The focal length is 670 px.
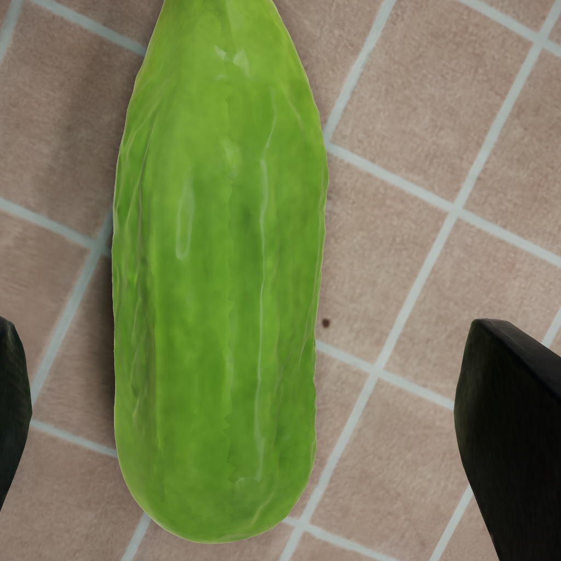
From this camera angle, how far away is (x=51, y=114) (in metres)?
0.159

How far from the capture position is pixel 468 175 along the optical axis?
173mm

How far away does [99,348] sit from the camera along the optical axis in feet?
0.550

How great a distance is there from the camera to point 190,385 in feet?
0.424

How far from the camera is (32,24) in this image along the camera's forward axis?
0.512 ft

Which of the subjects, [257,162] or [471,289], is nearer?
[257,162]

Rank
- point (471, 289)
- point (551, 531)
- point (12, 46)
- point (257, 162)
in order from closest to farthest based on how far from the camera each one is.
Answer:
point (551, 531) < point (257, 162) < point (12, 46) < point (471, 289)

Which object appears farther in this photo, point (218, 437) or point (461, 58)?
point (461, 58)

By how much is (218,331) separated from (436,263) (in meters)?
0.073

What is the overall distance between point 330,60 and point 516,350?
0.094m

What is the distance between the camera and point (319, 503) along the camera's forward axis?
0.182 metres

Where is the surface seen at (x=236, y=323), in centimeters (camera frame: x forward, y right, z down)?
(12.9, -0.9, 0.8)

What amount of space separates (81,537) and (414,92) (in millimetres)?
145

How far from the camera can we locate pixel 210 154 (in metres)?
0.126

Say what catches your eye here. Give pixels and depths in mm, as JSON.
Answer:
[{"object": "green vegetable", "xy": [225, 315], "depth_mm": 129}]

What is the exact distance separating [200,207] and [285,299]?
0.025 m

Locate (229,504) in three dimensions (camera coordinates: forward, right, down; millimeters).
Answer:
(135, -10, 45)

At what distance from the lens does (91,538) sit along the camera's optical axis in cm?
17.8
